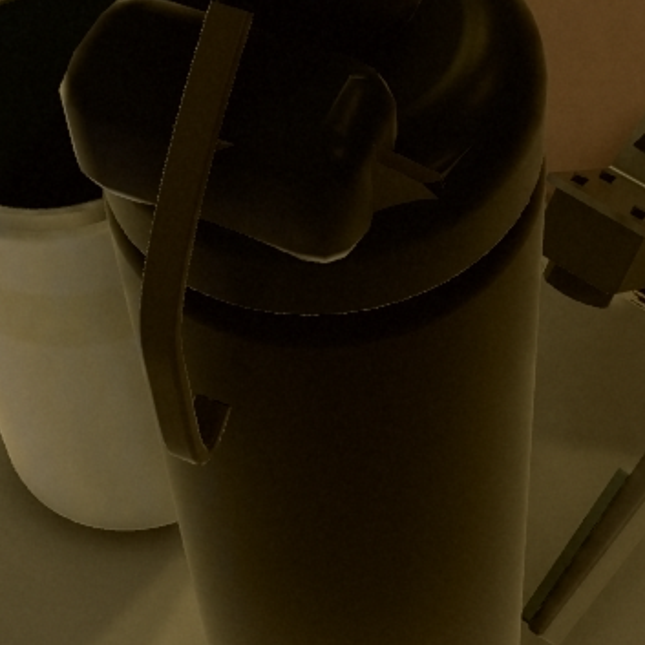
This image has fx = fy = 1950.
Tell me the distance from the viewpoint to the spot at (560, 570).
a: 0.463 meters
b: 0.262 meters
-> a
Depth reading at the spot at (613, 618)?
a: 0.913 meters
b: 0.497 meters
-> b
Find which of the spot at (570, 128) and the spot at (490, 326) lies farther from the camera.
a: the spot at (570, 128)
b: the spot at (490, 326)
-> a
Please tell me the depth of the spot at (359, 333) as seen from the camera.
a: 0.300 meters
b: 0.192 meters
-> a
